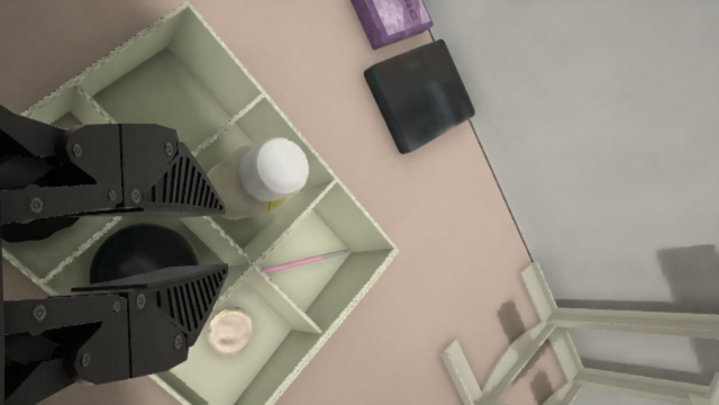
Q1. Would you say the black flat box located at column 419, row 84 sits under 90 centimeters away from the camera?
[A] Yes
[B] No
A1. A

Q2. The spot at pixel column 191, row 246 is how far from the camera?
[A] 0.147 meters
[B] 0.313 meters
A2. B

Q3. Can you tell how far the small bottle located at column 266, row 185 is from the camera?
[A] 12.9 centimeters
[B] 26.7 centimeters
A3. B

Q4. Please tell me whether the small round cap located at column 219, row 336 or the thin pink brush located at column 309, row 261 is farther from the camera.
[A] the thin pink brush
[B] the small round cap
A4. A

